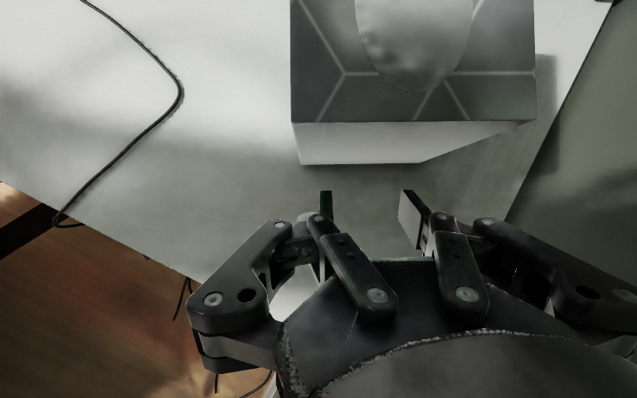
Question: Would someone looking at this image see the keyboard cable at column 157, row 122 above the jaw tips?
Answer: Yes.

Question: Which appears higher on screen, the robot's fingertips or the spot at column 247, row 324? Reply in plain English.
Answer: In the image, the robot's fingertips appear higher than the spot at column 247, row 324.

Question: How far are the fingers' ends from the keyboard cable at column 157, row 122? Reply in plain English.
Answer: The fingertips are 20.6 centimetres from the keyboard cable at column 157, row 122.

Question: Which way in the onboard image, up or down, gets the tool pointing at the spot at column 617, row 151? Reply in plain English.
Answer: Needs to go up.

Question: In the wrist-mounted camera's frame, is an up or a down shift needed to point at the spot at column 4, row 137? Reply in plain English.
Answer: Nudge it up.

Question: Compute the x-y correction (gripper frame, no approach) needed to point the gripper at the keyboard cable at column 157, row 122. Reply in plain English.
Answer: To line the gripper up with the keyboard cable at column 157, row 122 in its own frame, it should move 18.1 centimetres left and 4.0 centimetres up.

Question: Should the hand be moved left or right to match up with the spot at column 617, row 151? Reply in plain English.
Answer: Right, I think.

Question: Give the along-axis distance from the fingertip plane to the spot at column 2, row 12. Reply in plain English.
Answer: 13.1 centimetres or so.

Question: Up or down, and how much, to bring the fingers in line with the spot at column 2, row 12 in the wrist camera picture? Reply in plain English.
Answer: Jog 13.4 centimetres up.

